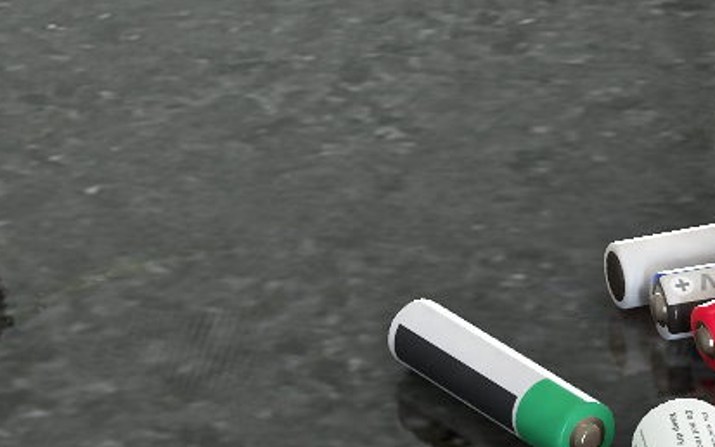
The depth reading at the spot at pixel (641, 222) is 621 mm.
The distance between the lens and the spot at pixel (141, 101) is 676 mm.
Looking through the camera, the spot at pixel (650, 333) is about 584 mm away.
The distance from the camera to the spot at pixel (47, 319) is 598 mm.
